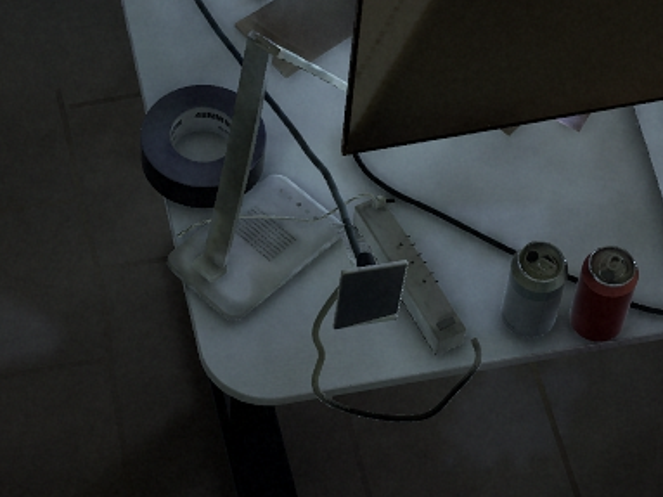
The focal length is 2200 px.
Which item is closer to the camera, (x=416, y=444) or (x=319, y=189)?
(x=319, y=189)

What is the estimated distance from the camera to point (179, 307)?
3.46 metres

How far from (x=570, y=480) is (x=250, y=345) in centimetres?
92.7

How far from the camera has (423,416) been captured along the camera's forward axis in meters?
2.62

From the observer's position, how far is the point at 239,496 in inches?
128.29

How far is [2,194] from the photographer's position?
11.664ft

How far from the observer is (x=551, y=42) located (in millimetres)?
2047

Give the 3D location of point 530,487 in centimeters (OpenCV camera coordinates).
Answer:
(30.0, 36.1, 331.9)

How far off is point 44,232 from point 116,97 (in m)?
0.29

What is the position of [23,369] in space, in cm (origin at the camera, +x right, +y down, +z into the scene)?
(-47.1, 18.5, 338.2)

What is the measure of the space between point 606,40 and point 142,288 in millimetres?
1534

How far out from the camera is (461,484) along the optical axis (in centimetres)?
331.6

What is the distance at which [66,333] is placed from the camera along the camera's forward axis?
11.224 feet

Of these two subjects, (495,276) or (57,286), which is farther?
(57,286)

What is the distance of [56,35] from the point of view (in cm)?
373.8

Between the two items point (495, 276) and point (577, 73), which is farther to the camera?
point (495, 276)

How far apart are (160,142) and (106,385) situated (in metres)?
0.81
